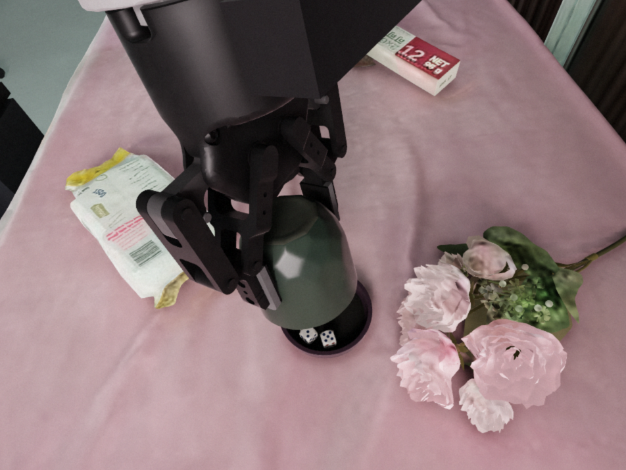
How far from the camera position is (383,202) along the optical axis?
16.71 inches

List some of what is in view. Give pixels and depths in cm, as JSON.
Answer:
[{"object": "pink artificial flower bouquet", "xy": [511, 324], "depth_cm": 26.2}]

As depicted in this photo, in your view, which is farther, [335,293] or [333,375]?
[333,375]

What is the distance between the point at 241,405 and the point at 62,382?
0.163 metres

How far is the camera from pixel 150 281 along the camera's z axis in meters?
0.359

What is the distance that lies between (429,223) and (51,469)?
39.2 cm

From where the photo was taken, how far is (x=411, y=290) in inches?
11.90

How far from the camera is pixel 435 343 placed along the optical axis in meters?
0.266

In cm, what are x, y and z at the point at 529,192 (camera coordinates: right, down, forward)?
(23.4, -4.6, 41.3)

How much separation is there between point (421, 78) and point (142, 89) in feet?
1.377

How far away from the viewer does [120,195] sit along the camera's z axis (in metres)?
0.419

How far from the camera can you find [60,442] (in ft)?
1.011

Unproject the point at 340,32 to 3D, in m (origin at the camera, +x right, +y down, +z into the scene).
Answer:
(0.008, -0.055, 0.106)

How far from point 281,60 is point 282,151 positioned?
0.101 m

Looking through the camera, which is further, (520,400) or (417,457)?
(417,457)

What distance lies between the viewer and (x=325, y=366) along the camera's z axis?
1.060 feet

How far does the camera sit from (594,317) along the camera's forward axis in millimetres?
327

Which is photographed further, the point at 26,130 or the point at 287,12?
the point at 26,130
